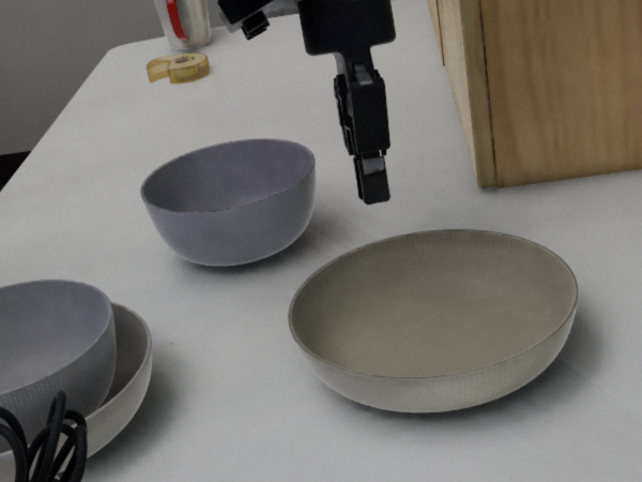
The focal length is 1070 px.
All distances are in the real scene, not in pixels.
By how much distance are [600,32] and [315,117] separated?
1.439ft

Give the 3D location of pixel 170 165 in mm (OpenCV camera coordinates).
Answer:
(-150, -75, 1073)

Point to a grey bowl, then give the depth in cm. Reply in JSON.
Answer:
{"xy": [254, 216], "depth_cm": 95.6}

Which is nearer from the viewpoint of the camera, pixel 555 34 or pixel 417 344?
pixel 417 344

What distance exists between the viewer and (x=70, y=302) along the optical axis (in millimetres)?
868

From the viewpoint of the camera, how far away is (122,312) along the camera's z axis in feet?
2.86

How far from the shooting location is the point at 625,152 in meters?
1.06

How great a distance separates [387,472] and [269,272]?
322 millimetres

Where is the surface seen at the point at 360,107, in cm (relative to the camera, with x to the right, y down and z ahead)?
(3.0, -10.2, 82.4)

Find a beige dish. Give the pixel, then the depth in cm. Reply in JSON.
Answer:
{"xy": [442, 326], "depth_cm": 85.5}

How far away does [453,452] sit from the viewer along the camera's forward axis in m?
0.72

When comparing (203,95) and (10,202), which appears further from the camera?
(203,95)

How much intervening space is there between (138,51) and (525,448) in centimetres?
121.8

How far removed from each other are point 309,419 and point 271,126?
2.057 ft

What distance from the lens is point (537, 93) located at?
1.03 m

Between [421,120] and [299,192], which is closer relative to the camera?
[299,192]

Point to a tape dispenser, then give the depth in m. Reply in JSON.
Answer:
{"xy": [182, 70], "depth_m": 1.554}

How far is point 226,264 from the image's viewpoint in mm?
991

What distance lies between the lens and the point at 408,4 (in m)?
1.76

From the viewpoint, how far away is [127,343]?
874mm
